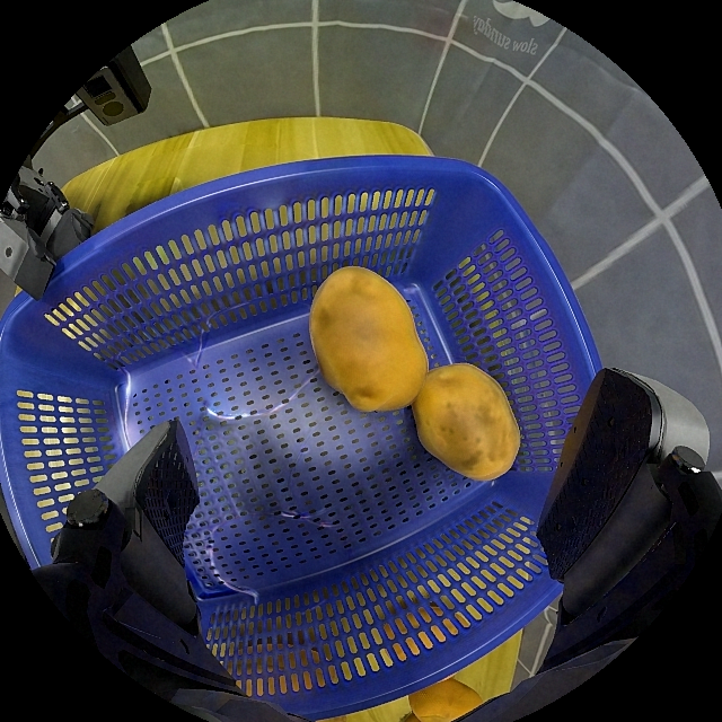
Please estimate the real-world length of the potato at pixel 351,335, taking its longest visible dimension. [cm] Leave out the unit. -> 9.1
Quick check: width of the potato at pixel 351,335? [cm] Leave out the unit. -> 6.1
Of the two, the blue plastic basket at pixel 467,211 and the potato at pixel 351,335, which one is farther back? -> blue plastic basket
